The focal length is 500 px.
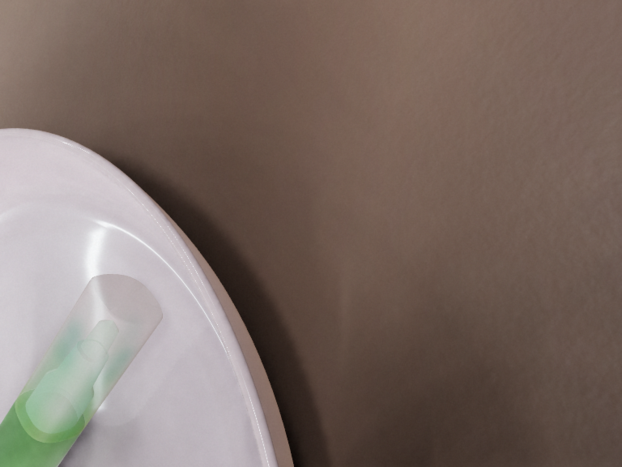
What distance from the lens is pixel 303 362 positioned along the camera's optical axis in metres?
0.097

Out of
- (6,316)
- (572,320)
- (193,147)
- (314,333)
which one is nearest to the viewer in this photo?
(572,320)

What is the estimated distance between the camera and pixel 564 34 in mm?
80

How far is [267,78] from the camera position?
109 millimetres

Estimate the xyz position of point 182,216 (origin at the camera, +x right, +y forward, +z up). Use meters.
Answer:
(-0.030, 0.117, 0.004)

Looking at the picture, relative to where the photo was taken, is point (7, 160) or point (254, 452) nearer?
point (254, 452)

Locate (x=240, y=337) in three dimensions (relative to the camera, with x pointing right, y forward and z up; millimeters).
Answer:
(-11, 79, -17)

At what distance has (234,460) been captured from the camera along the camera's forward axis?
96 mm

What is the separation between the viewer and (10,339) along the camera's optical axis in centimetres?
13.6

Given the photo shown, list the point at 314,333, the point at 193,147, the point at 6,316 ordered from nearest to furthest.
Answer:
the point at 314,333 < the point at 193,147 < the point at 6,316

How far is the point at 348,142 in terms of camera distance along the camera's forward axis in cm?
9.7

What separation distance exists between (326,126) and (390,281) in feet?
0.111

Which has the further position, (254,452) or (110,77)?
(110,77)

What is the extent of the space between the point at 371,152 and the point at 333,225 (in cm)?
1.6

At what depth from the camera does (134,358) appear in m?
0.111

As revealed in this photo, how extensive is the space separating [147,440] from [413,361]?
0.061 meters

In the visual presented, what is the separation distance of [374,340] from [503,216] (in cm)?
3.1

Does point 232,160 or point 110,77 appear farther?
point 110,77

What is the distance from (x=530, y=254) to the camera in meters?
0.079

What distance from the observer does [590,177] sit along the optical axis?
76 mm

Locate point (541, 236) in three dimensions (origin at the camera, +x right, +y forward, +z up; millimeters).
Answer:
(36, 78, 0)
